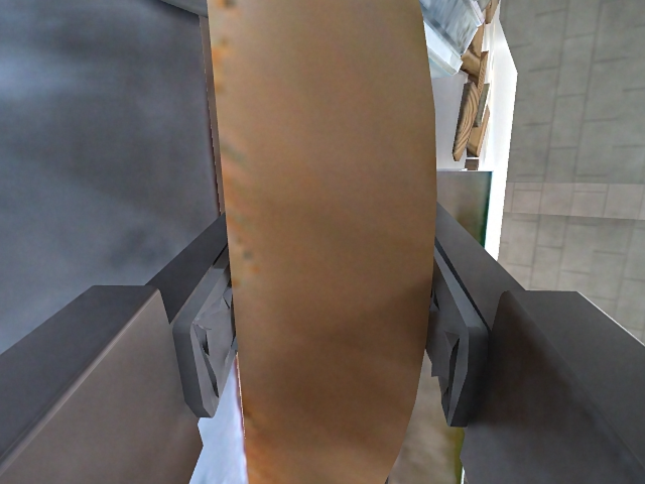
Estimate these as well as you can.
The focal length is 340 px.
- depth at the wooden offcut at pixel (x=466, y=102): 0.501m
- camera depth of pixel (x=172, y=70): 0.116m
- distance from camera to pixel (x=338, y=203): 0.043m
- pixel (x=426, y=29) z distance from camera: 0.159m
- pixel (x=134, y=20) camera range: 0.104m
